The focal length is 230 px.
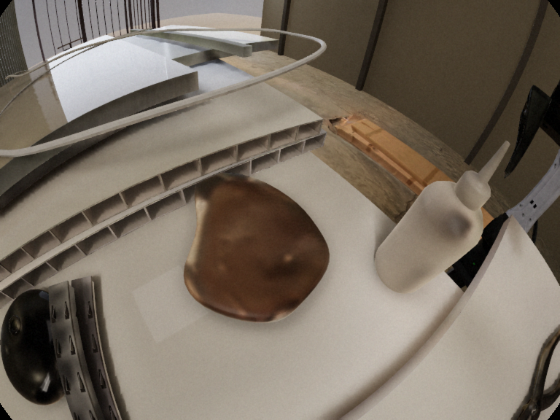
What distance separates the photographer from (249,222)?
151 mm

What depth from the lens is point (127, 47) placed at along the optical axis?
0.259 meters

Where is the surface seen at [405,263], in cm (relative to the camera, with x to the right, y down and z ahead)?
(7.5, 3.2, 12.3)

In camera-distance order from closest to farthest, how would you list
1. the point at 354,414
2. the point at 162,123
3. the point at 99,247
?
the point at 354,414
the point at 99,247
the point at 162,123

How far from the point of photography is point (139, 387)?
0.289ft

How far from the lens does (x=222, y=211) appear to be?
154 mm

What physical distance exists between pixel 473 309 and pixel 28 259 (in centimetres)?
32.9

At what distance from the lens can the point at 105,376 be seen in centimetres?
8.1

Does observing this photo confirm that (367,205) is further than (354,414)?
Yes

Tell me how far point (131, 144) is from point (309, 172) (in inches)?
6.21

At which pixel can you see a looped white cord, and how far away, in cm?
(103, 130), 10.0 cm

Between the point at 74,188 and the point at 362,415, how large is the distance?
0.229 meters

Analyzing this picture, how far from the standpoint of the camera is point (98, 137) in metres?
0.152

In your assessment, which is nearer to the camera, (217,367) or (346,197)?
(217,367)

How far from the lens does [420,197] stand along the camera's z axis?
4.43 inches

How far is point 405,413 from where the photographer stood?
7.8 cm

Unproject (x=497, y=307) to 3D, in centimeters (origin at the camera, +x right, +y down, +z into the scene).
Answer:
(17.4, 7.8, 11.8)

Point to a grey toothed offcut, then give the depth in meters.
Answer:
(57,310), 0.086 meters

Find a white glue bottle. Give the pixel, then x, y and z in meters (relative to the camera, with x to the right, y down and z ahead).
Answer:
(434, 215), at (0.077, 0.003, 0.099)

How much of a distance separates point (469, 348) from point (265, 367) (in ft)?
0.439
